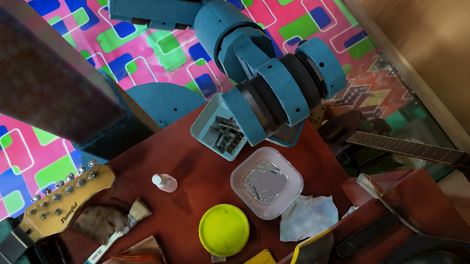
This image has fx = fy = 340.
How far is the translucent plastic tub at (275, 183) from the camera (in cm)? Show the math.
Real size ≈ 12.0 cm
Edge pixels: (245, 160), (289, 205)
Apparent size = √((289 − 245)² + (205 − 160)²) = 63 px
Depth = focal length × real size / apparent size = 340 × 12.0 / 63 = 64.8 cm
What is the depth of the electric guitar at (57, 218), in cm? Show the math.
Real size ≈ 7.4 cm
Edge pixels: (43, 197), (65, 230)
Apparent size = √((65 − 43)² + (230 − 197)²) = 40 px
Depth = focal length × real size / apparent size = 340 × 7.4 / 40 = 62.9 cm
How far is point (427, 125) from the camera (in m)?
1.587
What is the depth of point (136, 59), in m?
1.664
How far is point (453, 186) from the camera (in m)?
1.362
